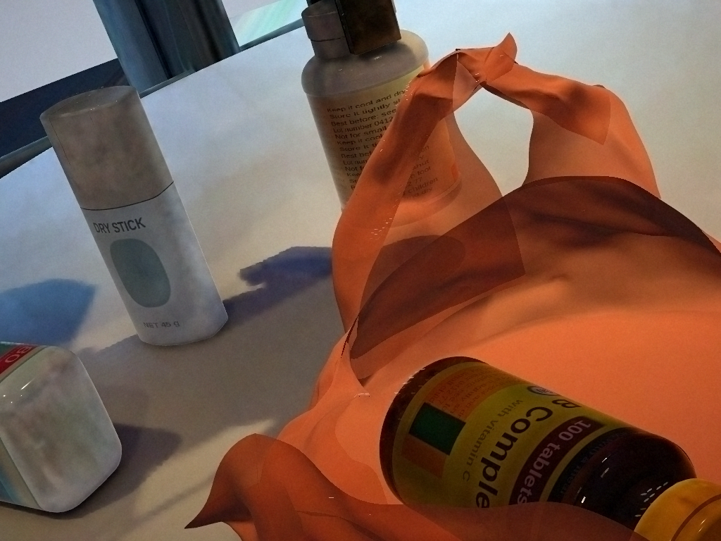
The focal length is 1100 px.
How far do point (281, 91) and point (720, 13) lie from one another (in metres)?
0.32

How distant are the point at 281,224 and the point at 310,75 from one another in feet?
0.49

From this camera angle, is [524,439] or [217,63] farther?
[217,63]

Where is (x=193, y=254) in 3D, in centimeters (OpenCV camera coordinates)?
(-7.5, -0.7, 49.6)

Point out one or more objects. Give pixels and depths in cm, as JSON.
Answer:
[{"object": "white deodorant stick", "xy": [143, 253], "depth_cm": 48.8}]

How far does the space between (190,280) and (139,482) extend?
107 millimetres

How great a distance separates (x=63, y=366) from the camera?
40.3 cm

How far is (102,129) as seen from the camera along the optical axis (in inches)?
18.16

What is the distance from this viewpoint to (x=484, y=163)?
1.949 feet

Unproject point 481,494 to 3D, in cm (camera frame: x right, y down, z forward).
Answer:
(3.2, 5.9, 28.9)

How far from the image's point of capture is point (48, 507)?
0.41 meters

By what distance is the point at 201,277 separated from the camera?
0.50 m

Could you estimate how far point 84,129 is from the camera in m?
0.46

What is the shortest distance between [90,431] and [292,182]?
0.28m

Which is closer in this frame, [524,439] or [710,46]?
[524,439]

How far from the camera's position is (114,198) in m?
0.48

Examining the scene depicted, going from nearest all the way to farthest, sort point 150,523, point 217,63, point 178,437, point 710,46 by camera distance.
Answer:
point 150,523 → point 178,437 → point 710,46 → point 217,63

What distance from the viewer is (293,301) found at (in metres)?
0.52
